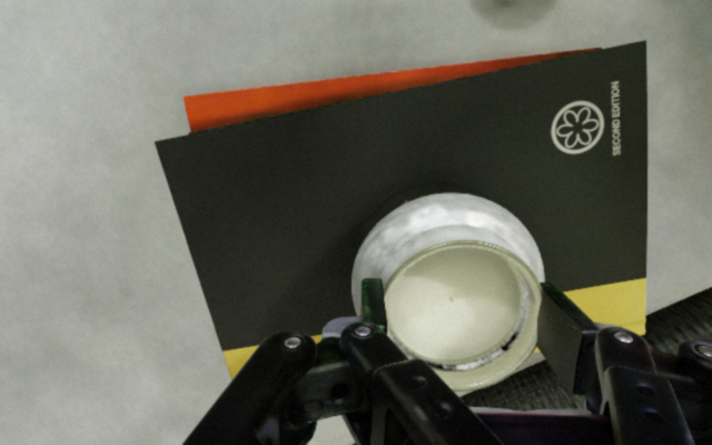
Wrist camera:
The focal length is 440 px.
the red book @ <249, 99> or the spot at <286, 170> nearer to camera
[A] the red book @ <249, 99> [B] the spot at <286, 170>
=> [B] the spot at <286, 170>
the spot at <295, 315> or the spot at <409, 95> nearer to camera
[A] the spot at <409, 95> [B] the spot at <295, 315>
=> [A] the spot at <409, 95>
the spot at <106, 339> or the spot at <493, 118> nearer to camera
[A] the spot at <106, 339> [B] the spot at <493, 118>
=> [B] the spot at <493, 118>
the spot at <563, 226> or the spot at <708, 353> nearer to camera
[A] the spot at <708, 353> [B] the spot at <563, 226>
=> [A] the spot at <708, 353>
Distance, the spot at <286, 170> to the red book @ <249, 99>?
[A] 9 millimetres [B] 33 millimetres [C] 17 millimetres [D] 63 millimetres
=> [D] 63 millimetres
